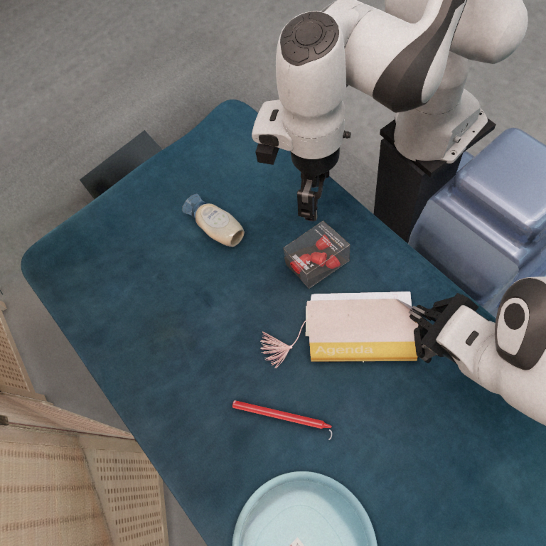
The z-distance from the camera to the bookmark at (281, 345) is 101 centimeters.
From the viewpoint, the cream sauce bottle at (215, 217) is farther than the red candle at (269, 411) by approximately 16 centimeters.
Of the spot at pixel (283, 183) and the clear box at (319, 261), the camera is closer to the clear box at (319, 261).
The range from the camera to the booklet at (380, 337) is 93 centimeters.
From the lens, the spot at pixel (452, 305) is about 71 centimeters away.
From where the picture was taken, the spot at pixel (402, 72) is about 58 centimeters away.
